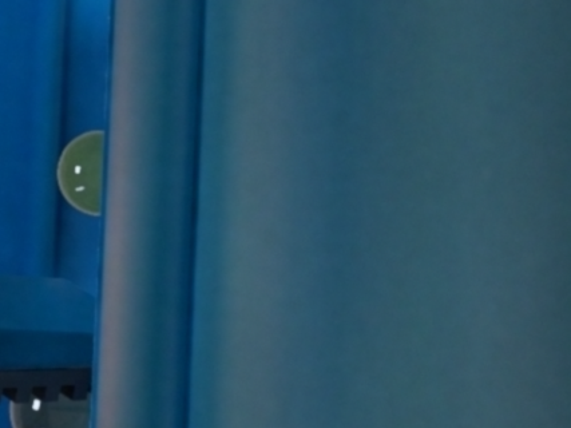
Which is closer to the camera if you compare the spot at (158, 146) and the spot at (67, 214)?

The spot at (158, 146)

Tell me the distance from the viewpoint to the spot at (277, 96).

197 mm

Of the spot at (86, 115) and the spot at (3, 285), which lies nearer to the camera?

The spot at (3, 285)

